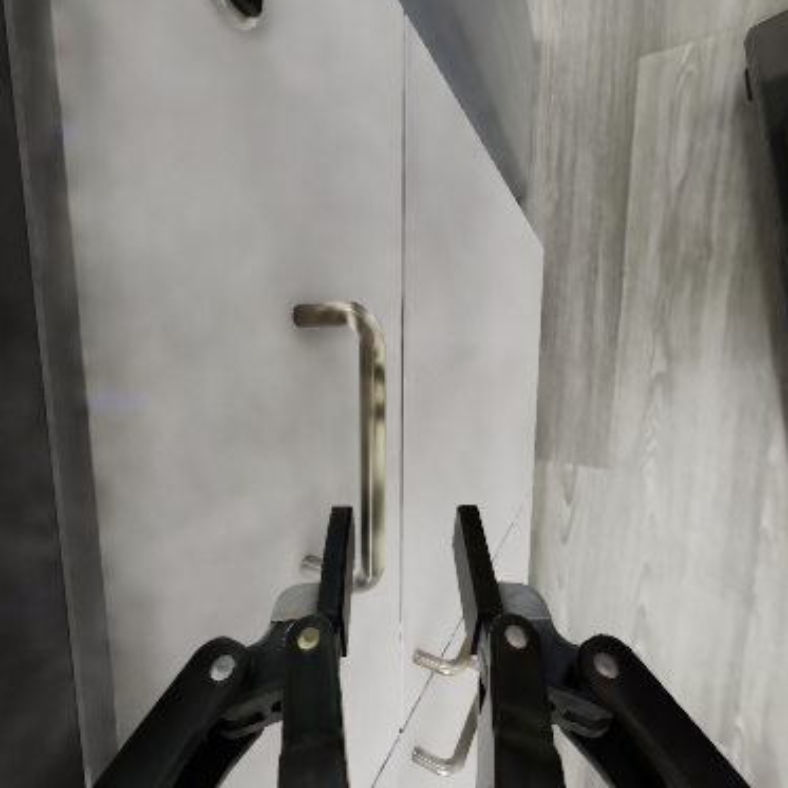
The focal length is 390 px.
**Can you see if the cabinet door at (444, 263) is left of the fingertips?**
no

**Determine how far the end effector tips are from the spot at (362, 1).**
~0.225 meters

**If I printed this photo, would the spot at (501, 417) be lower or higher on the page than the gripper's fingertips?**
higher

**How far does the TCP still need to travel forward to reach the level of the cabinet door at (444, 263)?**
~0.197 meters

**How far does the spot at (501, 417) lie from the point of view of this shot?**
~0.477 meters

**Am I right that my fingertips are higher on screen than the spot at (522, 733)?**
yes

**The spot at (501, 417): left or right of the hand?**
right

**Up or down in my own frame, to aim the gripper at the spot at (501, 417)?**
down

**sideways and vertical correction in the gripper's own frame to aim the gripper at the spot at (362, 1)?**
left 0.017 meters / up 0.169 meters

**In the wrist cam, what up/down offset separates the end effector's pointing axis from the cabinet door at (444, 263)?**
up 0.045 meters

